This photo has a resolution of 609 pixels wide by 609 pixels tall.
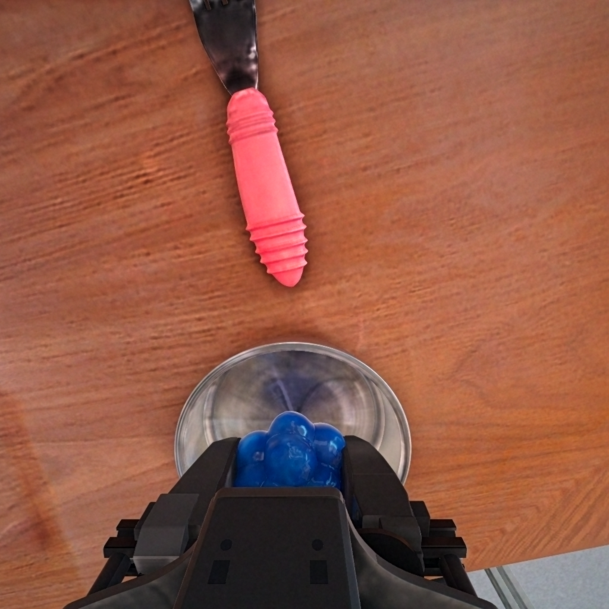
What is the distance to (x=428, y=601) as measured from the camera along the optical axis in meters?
0.077

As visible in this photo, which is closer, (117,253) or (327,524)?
(327,524)

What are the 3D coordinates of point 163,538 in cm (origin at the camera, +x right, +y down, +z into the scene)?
(-3.7, 6.2, 9.0)

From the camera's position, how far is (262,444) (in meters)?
0.130

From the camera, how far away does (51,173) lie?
0.487 ft

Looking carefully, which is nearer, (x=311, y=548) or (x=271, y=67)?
(x=311, y=548)

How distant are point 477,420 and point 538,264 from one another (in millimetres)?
81

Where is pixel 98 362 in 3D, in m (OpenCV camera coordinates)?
(-0.100, 0.028, 0.166)

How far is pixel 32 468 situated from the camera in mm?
177

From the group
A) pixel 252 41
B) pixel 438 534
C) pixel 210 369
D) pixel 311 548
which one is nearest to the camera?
pixel 311 548

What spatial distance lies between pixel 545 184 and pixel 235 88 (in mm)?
137

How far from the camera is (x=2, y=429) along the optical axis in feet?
0.566

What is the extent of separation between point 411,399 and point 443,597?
0.098 metres

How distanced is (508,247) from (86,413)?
21.8 cm

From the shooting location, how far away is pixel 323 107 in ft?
0.472

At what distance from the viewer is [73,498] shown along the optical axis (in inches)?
7.11

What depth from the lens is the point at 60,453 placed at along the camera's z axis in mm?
175
